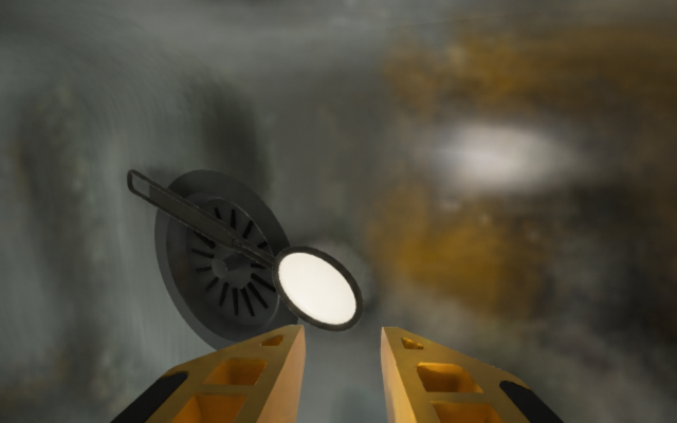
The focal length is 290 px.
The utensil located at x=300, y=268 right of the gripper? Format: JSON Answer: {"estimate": false}
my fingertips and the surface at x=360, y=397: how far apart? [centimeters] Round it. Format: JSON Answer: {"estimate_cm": 6}
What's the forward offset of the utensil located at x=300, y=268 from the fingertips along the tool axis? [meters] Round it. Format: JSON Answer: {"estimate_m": 0.04}
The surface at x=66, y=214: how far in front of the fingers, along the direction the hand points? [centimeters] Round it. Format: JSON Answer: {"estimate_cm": 11}
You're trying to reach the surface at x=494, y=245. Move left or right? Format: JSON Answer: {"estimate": "right"}
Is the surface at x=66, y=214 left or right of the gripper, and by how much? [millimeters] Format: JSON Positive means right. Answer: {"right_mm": -192}
